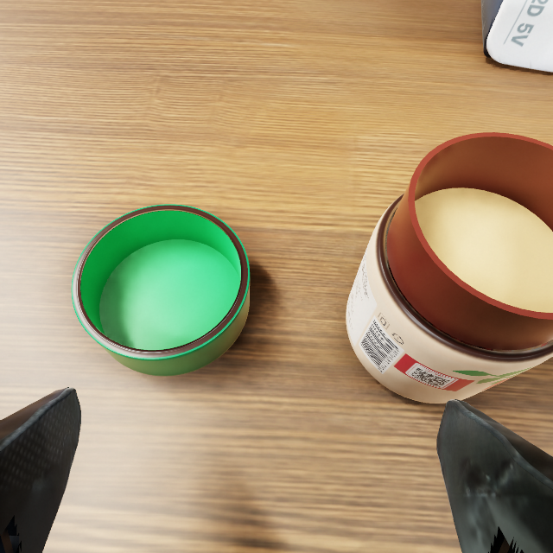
| pixel (226, 537) depth (mm) | 148 |
| pixel (535, 378) to pixel (444, 500) dist (mm) | 63 |
| pixel (535, 378)/pixel (497, 62) closer to camera | pixel (535, 378) |
